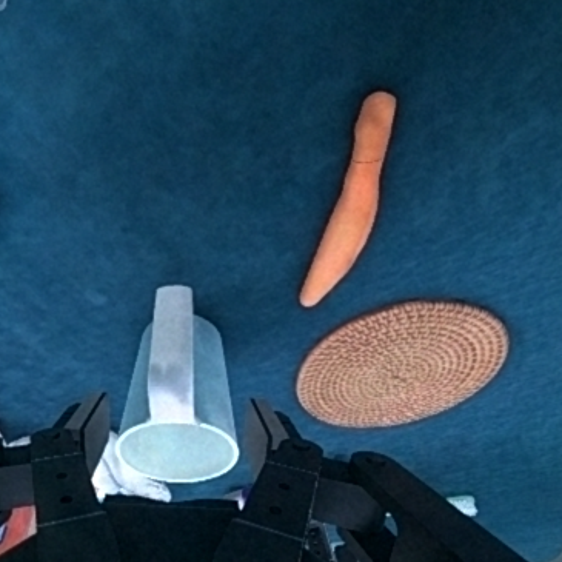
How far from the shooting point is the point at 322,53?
0.21 m

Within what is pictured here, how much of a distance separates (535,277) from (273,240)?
0.17 meters

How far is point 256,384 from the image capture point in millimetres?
340

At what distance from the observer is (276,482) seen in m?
0.08

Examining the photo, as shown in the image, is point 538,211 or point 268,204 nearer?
point 268,204

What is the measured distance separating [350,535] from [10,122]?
0.24 metres

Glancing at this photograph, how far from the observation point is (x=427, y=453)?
0.45 meters

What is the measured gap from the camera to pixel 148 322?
0.28 metres

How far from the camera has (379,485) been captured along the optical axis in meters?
0.09

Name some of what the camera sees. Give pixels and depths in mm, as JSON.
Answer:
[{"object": "light blue container", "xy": [187, 391], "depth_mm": 180}, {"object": "coaster", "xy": [450, 351], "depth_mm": 340}]

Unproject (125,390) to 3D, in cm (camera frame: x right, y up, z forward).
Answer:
(-14.7, -10.1, 31.9)

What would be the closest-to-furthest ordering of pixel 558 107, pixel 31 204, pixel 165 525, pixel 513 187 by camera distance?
pixel 165 525, pixel 31 204, pixel 558 107, pixel 513 187

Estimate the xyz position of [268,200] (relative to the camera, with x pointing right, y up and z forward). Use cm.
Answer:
(-1.4, 4.1, 24.6)

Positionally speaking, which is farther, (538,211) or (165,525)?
(538,211)

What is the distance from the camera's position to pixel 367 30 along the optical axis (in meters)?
0.21

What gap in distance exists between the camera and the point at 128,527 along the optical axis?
0.06m

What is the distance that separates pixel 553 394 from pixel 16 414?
510mm

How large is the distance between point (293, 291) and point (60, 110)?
17.6cm
